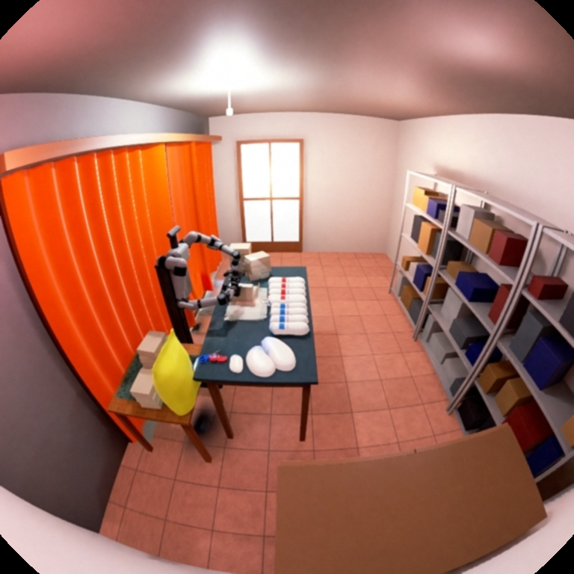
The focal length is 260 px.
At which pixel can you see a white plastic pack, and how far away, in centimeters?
(279,355), 148.3 centimeters

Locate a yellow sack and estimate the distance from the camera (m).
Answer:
(167, 371), 1.202 m

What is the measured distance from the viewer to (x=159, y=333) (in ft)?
5.116

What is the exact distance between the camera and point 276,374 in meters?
1.427

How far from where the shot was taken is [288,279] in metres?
2.227

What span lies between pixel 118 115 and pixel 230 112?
3.129 ft

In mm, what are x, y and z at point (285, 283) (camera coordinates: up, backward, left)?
(28, -2160, 9)

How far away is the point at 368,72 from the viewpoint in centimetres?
131.9

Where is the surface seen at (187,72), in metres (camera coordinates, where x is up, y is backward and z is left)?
(1.425, -1.229, 0.661)

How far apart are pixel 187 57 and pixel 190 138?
1553mm

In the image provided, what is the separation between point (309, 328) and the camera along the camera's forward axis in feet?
5.810

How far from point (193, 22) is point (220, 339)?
176.3cm

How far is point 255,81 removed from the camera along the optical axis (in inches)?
66.19

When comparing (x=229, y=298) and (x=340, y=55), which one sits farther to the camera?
(x=229, y=298)

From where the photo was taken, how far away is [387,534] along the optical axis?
44.1 centimetres

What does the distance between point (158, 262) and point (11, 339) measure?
1.105 metres

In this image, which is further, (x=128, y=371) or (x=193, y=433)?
(x=128, y=371)

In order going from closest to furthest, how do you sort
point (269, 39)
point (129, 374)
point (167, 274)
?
point (269, 39), point (129, 374), point (167, 274)

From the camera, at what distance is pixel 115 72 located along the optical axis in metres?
0.897
